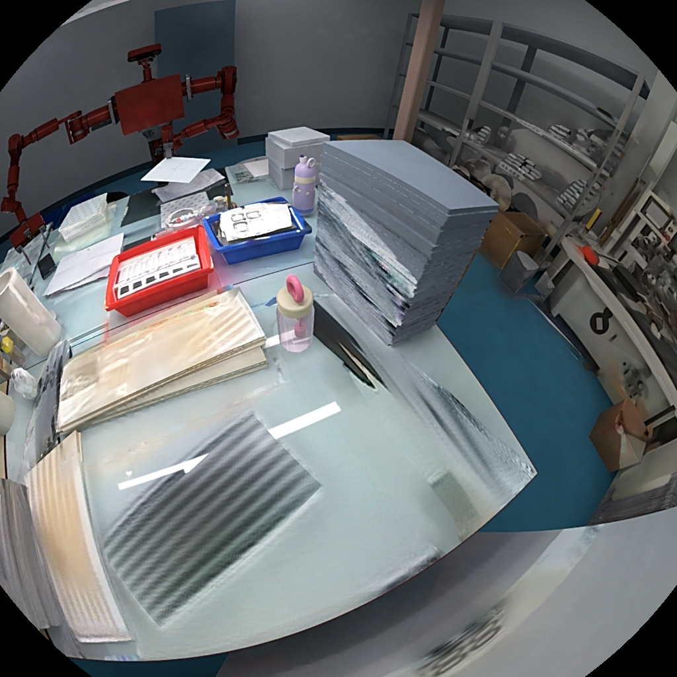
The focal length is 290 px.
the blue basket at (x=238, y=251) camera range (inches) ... 28
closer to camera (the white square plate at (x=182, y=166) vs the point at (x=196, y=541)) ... point at (x=196, y=541)
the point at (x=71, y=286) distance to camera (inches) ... 25
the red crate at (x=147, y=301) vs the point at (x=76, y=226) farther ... point at (x=76, y=226)
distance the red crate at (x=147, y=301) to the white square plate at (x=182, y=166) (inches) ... 20
